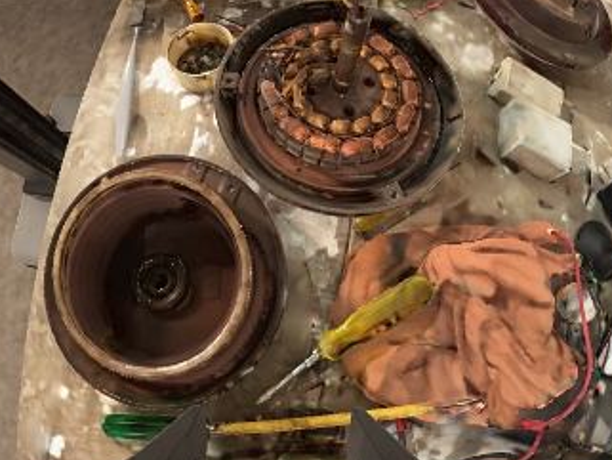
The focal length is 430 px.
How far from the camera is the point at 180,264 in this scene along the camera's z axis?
32.3cm

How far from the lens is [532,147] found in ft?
1.115

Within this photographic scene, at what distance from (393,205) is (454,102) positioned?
11.2 cm

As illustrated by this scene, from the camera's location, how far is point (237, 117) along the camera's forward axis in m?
0.332

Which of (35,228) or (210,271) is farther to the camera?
(35,228)

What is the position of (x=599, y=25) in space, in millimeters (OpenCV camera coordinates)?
(332, -245, 373)

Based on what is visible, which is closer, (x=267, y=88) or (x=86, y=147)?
(x=267, y=88)

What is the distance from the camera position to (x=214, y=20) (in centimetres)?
38.9

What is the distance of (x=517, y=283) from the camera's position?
0.301 metres

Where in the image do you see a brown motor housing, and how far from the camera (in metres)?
[176,336], 0.320 metres

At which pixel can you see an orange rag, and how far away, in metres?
(511, 352), 0.278 metres

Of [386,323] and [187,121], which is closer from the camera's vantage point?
[386,323]

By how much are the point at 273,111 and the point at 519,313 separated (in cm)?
24.1

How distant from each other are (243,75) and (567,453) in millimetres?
459

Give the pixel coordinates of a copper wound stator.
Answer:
(359,83)

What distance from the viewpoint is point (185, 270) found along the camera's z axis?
0.329 meters

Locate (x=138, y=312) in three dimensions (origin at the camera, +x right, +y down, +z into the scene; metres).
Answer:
(-0.136, 0.064, 0.323)

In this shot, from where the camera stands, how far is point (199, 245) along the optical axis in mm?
337

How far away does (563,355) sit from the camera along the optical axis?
0.953ft

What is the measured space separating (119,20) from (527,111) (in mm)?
407
